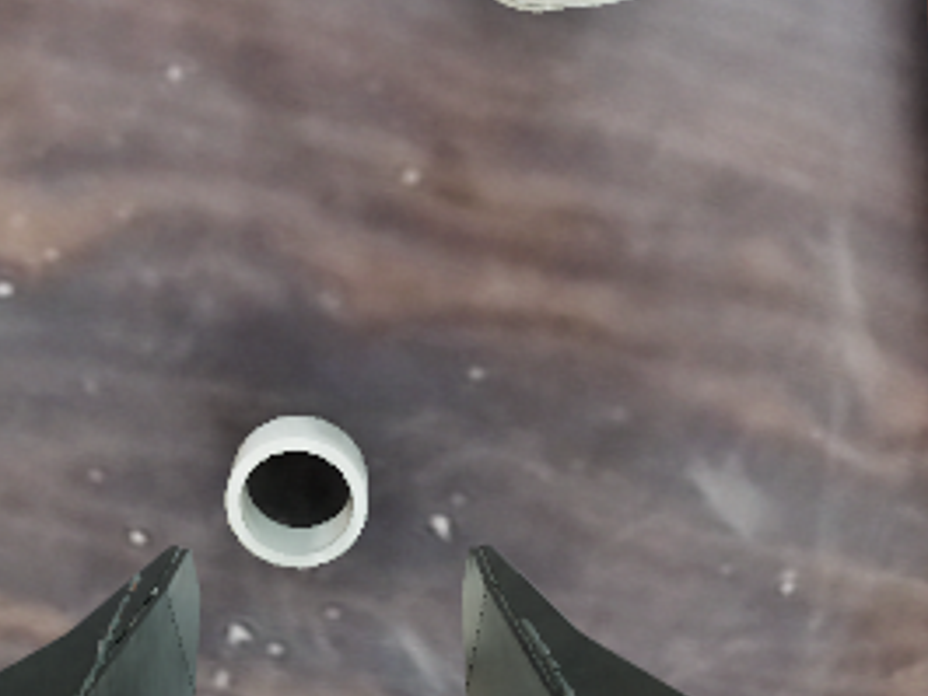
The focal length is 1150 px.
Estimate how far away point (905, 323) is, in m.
0.174
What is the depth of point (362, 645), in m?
0.190
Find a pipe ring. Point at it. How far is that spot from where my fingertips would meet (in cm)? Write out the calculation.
Where the fingertips would meet: pixel (326, 536), depth: about 14.1 cm
Pipe ring: pixel (257, 533), depth: about 17.5 cm
Ahead = object depth - fingertip depth = 17.5 - 14.1 = 3.4 cm
Right of the fingertips: about -1.2 cm
Down from the fingertips: about 0.4 cm
Distance = sqrt(ahead^2 + right^2 + down^2) = sqrt(3.4^2 + (-1.2)^2 + 0.4^2) = 3.6 cm
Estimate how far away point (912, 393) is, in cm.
17.7
